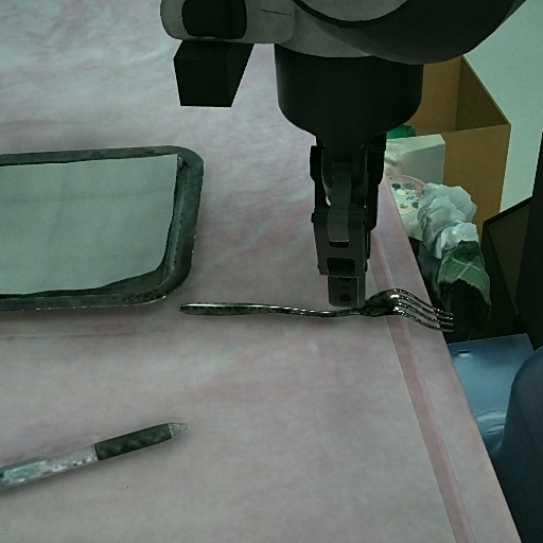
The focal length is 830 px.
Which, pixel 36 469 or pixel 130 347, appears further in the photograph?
pixel 130 347

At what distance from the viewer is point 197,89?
39.6 centimetres

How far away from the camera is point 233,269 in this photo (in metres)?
0.588

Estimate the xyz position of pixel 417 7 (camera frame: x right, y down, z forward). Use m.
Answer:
(0.040, -0.072, 0.229)

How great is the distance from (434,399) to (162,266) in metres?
0.213

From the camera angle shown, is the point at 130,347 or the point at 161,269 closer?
the point at 130,347

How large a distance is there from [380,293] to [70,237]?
23.8cm

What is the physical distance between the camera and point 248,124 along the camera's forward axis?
28.74 inches

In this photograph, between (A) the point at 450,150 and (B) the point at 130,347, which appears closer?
(B) the point at 130,347

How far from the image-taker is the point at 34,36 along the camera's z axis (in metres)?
0.894

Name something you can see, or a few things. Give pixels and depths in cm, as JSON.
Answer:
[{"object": "rectangular sheet", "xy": [39, 204], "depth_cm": 65.4}, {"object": "pen", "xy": [149, 434], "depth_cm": 47.3}, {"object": "fork", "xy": [381, 308], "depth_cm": 52.8}]

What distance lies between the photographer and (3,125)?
76.0 centimetres

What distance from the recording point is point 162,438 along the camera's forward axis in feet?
1.558

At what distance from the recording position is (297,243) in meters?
0.605

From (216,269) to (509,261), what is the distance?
2.428 feet

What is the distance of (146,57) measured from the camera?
0.838 m

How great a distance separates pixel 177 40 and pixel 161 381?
0.463 metres

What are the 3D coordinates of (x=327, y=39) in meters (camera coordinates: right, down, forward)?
(0.025, -0.103, 0.370)
